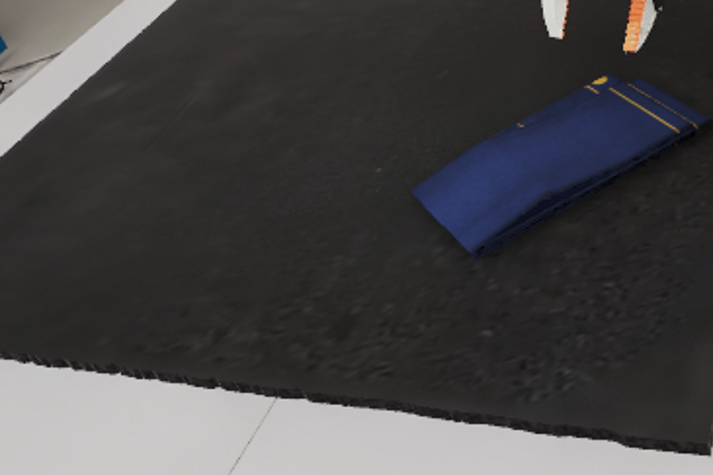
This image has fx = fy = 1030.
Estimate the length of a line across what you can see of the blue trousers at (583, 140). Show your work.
Actual span ≈ 25.6 cm
Opposite edges: (440, 222), (666, 93)
Span in the image = √((666 - 440)² + (222 - 93)²) = 260 px
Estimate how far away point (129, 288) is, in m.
1.018
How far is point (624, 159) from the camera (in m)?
0.925
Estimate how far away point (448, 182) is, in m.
0.973
